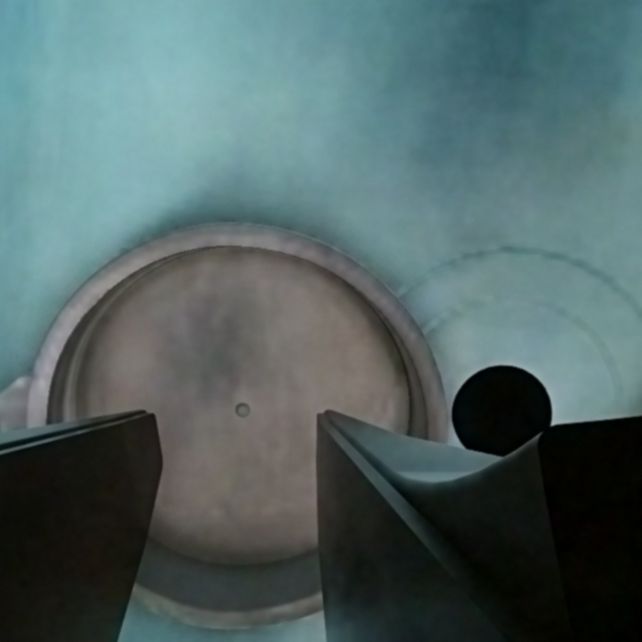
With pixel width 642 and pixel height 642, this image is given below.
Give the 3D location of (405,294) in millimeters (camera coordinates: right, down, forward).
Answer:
(15, -5, 114)

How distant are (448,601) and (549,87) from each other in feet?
0.33

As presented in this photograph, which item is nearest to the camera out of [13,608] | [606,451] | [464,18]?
[606,451]

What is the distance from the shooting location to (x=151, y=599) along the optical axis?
10.9 centimetres

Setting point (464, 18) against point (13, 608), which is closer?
point (13, 608)

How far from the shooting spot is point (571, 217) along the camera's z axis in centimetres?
11.1

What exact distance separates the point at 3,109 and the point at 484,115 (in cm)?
7.9

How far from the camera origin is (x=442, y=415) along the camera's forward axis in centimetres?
10.3

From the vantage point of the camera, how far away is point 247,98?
0.344 ft

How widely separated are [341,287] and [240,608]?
0.05m

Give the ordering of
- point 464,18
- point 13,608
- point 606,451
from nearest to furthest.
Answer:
point 606,451, point 13,608, point 464,18

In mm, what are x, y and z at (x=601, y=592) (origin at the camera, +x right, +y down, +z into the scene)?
(10, 10, 26)

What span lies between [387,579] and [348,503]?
0.67 inches

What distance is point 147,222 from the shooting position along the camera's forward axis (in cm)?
10.9

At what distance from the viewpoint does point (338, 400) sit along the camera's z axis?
4.49 inches

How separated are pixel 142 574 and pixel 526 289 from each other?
8.0 centimetres

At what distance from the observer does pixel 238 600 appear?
11.2 centimetres

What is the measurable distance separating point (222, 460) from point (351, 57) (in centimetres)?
7.1

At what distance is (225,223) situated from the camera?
96 mm

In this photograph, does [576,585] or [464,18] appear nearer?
[576,585]

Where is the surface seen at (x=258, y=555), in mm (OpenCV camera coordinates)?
(-11, 41, 120)

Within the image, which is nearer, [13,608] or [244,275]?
[13,608]

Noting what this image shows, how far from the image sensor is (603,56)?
10.5 centimetres
